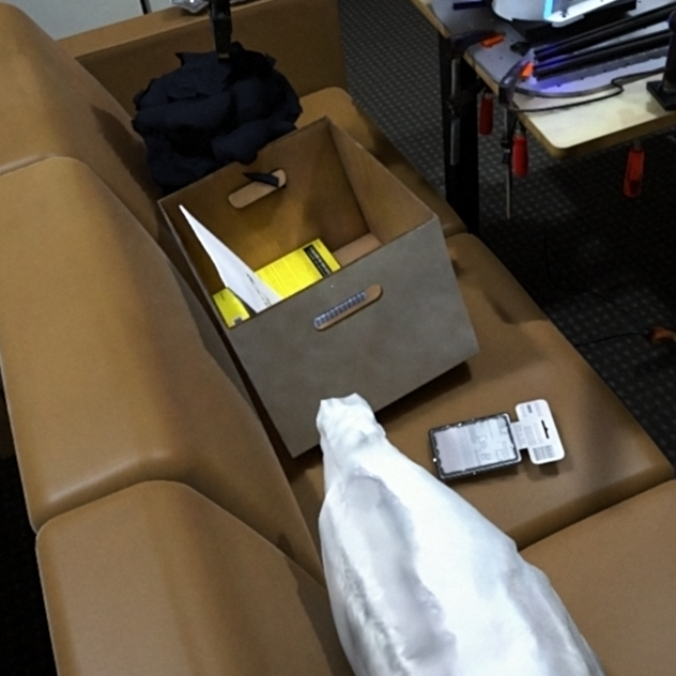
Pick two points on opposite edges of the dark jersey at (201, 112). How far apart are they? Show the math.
True size ≈ 27.2 cm
Edges: (139, 134), (289, 82)
Size in the image = √((289 - 139)² + (134 - 82)²) = 159 px
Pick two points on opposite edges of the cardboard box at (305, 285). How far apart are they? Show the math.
True size ≈ 31.6 cm
Edges: (223, 330), (437, 215)
Size in the image = √((437 - 223)² + (330 - 215)²) = 243 px
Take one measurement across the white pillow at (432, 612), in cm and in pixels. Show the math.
True size ≈ 18.5 cm
Edges: (345, 654), (531, 565)
Size in the image = √((531 - 345)² + (654 - 565)²) = 206 px
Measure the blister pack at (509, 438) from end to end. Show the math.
True size ≈ 17.5 cm
Edges: (433, 455), (556, 428)
Size in the image = √((556 - 433)² + (455 - 428)²) = 126 px
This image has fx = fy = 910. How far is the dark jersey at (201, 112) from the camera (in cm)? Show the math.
Distance = focal length × true size / size in the image = 910 × 27.2 / 159 = 155.7 cm
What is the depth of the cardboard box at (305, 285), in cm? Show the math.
Distance = focal length × true size / size in the image = 910 × 31.6 / 243 = 118.3 cm
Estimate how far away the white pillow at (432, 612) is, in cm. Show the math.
Distance = focal length × true size / size in the image = 910 × 18.5 / 206 = 81.7 cm
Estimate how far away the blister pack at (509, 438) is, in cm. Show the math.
Distance = focal length × true size / size in the image = 910 × 17.5 / 126 = 126.4 cm
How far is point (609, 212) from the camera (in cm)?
233.7
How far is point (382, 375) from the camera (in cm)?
128.8
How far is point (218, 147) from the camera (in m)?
1.488
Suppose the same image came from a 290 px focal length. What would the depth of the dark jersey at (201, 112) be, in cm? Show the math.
Distance = focal length × true size / size in the image = 290 × 27.2 / 159 = 49.6 cm
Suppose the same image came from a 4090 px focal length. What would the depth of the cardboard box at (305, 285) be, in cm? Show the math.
Distance = focal length × true size / size in the image = 4090 × 31.6 / 243 = 531.9 cm
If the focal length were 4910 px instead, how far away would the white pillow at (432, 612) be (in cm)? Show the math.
Distance = focal length × true size / size in the image = 4910 × 18.5 / 206 = 440.9 cm
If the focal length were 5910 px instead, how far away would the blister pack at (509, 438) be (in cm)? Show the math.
Distance = focal length × true size / size in the image = 5910 × 17.5 / 126 = 820.8 cm
